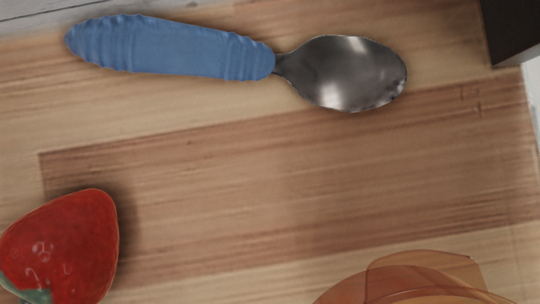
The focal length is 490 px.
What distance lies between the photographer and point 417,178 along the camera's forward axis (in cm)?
19.9

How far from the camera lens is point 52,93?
202mm

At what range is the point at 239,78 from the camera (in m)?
0.189

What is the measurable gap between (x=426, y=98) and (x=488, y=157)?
0.035 meters

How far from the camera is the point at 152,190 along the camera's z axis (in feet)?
0.655

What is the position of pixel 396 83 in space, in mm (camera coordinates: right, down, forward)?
(50, -27, 190)

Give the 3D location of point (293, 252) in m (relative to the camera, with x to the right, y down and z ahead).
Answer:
(0.010, 0.041, 0.198)

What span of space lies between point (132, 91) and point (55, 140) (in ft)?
0.124

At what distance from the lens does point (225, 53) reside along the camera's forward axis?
7.30 inches

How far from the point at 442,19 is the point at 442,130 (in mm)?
46

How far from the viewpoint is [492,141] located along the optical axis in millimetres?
199

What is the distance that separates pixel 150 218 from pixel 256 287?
5.2 centimetres

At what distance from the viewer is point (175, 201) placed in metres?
0.199

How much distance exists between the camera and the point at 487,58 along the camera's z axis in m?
0.201
